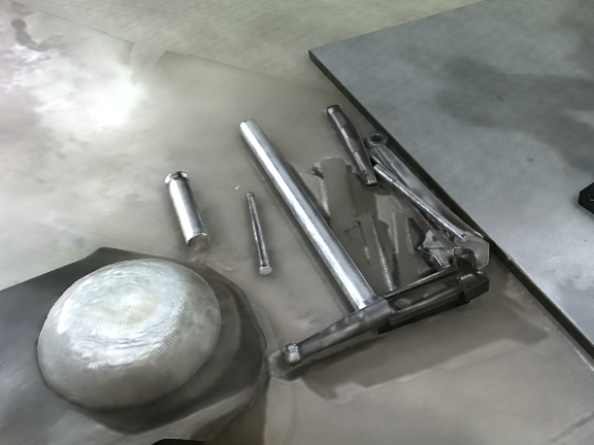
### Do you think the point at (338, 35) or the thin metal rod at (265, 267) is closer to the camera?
thin metal rod at (265, 267)

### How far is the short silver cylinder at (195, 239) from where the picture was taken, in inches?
29.6

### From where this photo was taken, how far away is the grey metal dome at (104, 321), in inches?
24.8

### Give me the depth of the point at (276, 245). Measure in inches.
30.0

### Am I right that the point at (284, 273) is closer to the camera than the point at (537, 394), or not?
no

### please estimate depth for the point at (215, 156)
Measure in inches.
34.8

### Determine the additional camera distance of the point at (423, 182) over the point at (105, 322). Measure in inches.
7.2

